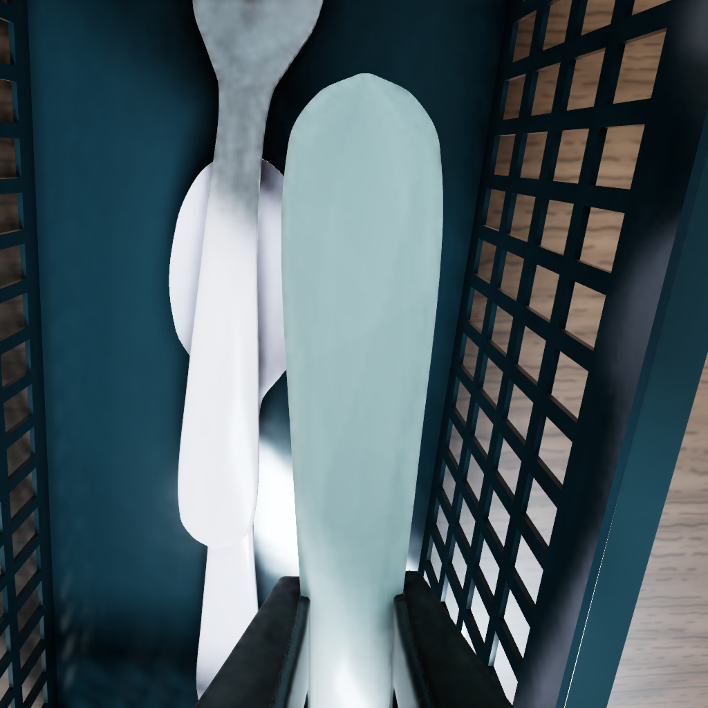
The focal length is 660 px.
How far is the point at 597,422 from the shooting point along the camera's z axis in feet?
0.309

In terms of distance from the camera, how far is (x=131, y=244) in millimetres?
153

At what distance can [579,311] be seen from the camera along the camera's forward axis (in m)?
0.163

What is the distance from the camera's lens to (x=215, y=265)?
0.135 m

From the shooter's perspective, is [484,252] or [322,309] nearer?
[322,309]

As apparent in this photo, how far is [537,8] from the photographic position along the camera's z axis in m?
0.124

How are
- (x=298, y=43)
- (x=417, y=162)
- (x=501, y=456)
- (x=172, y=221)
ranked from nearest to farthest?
(x=417, y=162) < (x=298, y=43) < (x=172, y=221) < (x=501, y=456)

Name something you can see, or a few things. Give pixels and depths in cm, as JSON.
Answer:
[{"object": "dark plastic container", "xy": [429, 54], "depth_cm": 14.2}]

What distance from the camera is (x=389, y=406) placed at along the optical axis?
7.9 centimetres

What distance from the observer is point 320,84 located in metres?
0.143

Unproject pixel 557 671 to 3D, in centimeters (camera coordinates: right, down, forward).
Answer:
(3.1, 4.8, 10.1)

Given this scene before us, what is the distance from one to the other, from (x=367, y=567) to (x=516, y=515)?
4.8 centimetres

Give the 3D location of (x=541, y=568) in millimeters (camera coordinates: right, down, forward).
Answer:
(52, 60, 186)

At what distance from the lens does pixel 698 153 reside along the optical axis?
0.076 m

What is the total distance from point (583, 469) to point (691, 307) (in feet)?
0.093

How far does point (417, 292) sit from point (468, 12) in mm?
92

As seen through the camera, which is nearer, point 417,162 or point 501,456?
point 417,162

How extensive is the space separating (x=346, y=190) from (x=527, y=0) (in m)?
0.081
